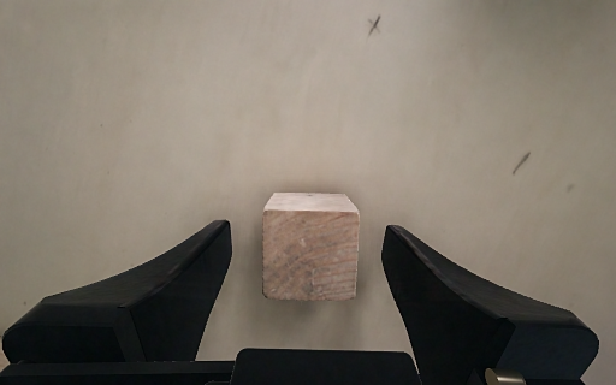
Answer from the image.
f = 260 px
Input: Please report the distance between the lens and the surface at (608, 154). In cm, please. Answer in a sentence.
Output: The z-distance from the camera to the surface at (608, 154) is 14.1 cm.
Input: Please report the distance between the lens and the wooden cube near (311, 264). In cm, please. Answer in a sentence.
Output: The z-distance from the camera to the wooden cube near (311, 264) is 10.5 cm.
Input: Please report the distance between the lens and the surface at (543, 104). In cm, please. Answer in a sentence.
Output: The z-distance from the camera to the surface at (543, 104) is 13.6 cm.
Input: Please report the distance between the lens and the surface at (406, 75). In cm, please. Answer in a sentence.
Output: The z-distance from the camera to the surface at (406, 75) is 13.3 cm.
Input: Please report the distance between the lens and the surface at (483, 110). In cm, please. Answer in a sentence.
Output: The z-distance from the camera to the surface at (483, 110) is 13.6 cm.
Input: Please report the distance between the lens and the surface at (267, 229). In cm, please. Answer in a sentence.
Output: The z-distance from the camera to the surface at (267, 229) is 10.3 cm.
